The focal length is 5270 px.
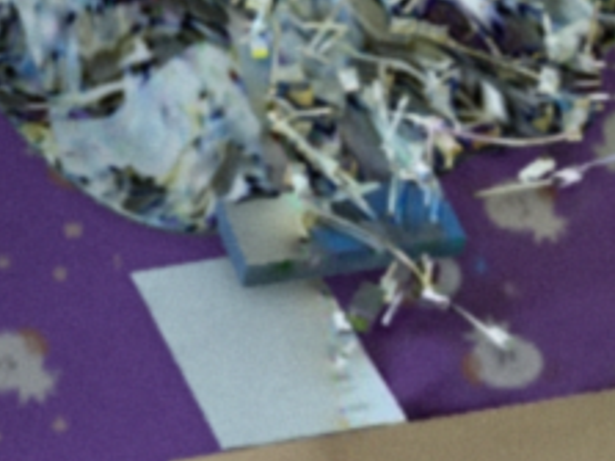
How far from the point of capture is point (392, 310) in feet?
8.18

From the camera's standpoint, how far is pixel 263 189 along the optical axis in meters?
2.52

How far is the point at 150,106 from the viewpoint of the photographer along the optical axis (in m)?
2.56

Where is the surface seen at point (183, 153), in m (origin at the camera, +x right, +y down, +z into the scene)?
(-0.060, -0.037, 2.543)

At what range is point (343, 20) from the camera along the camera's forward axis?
8.472ft

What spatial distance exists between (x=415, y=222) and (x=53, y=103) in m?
0.19

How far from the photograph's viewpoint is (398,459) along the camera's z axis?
2.44m

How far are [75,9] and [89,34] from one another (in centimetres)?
1.4

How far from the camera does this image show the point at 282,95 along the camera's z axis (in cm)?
255.2

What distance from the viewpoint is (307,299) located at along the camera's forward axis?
2502mm

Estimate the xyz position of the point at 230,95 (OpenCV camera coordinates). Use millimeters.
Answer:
(-37, -65, 2543)

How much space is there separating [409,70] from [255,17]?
0.08 m

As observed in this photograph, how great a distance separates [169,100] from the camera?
2552 mm

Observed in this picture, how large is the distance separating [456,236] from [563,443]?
0.414ft
